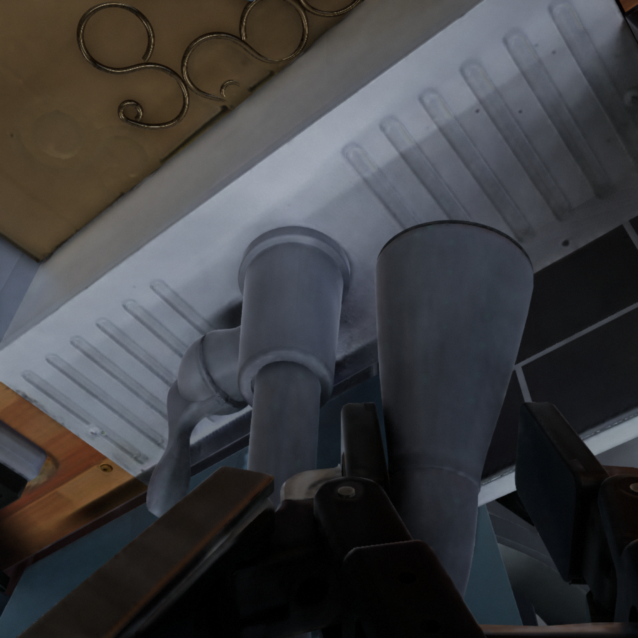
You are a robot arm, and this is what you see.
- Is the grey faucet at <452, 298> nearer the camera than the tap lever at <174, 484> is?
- Yes.
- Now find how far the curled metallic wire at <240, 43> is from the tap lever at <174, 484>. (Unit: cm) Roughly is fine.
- That's roughly 22cm.
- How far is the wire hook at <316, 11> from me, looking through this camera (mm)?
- 370mm.
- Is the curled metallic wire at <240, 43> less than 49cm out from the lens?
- Yes.
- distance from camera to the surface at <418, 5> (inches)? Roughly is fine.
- About 12in from the camera.
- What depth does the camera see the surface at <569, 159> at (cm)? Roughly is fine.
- I'd estimate 30cm.
